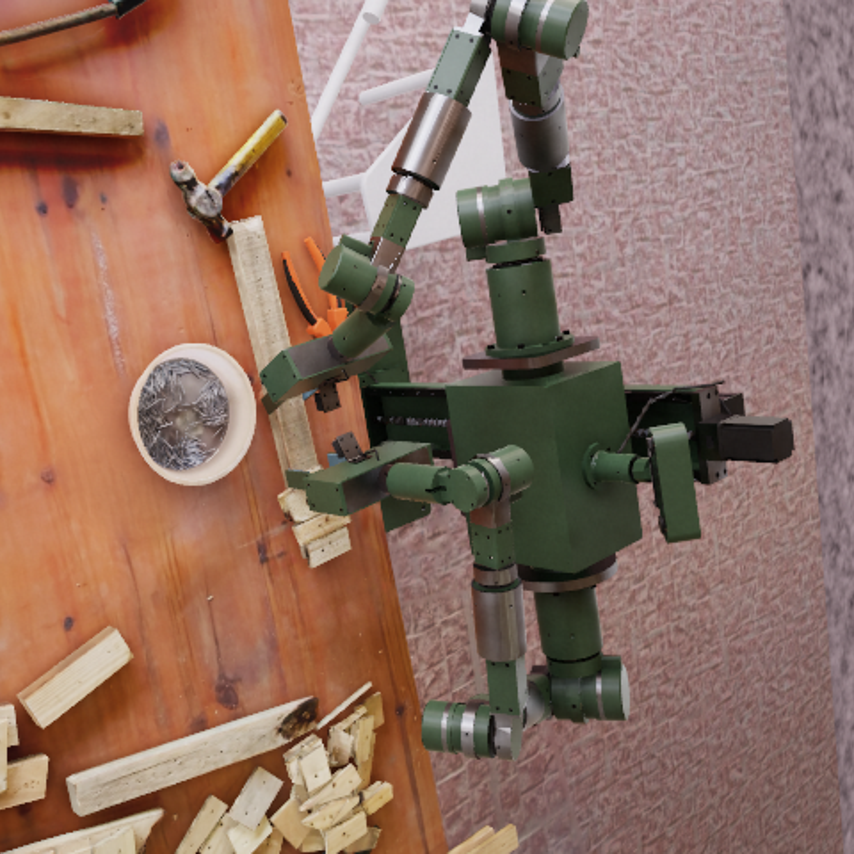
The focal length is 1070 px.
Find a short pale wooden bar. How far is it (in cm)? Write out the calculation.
Position in the image: (95, 668)
Edge pixels: (28, 713), (123, 640)
Apparent size = sqrt((123 - 28)**2 + (713 - 640)**2) = 120 px
Physical size ~ 13.5 cm
Distance from the camera = focal length * physical size / apparent size = 1070 * 13.5 / 120 = 120.4 cm
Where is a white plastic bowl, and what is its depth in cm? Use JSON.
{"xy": [209, 467], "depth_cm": 135.1}
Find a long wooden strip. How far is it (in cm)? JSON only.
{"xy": [264, 335], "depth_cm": 139.3}
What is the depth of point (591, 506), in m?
1.509
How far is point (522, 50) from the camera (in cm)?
115.9
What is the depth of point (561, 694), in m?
1.625
